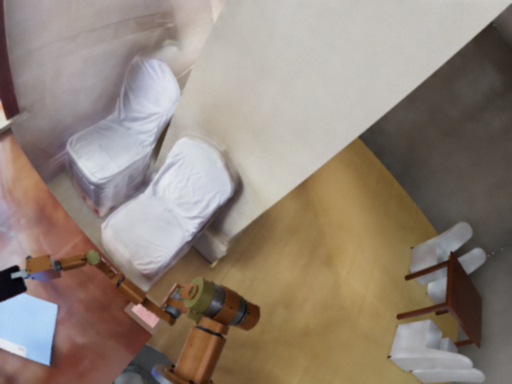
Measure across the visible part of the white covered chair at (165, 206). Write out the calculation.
True size ≈ 42.6 cm
Endpoints: (146, 189), (198, 237)
Apparent size = √((198 − 146)² + (237 − 189)²) = 71 px
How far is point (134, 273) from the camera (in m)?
1.36
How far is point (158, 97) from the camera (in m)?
1.34
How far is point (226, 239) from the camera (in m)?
1.74
